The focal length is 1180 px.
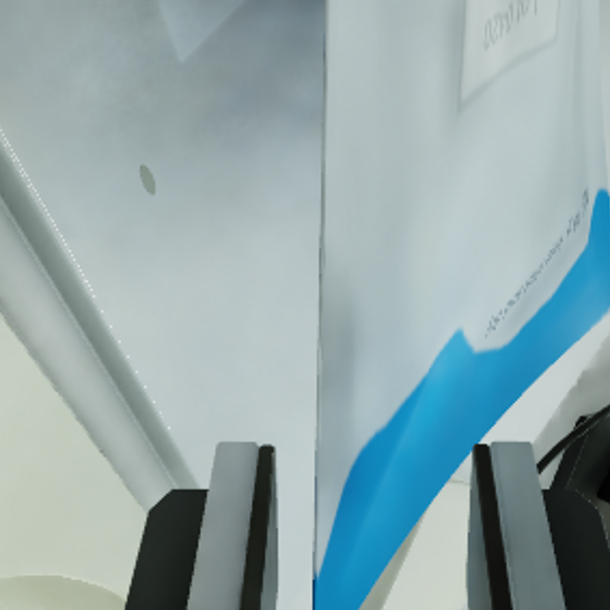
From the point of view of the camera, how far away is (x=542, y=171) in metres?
0.193

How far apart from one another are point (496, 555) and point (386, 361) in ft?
0.116

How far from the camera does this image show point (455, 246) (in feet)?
0.520

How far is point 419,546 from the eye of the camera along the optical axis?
0.981 feet

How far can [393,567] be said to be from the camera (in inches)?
11.64

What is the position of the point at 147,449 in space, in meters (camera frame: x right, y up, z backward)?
(-0.029, -0.027, -0.217)

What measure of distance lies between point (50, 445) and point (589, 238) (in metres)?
0.110

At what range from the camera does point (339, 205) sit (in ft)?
0.402

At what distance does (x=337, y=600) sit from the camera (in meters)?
0.146

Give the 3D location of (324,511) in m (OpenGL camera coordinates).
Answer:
(0.002, -0.024, -0.135)

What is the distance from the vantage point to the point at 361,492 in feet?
0.477

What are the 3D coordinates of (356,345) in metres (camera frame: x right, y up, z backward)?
(0.006, -0.005, -0.135)

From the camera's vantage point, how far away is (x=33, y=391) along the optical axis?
7.06 inches

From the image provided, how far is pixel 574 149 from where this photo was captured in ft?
0.704
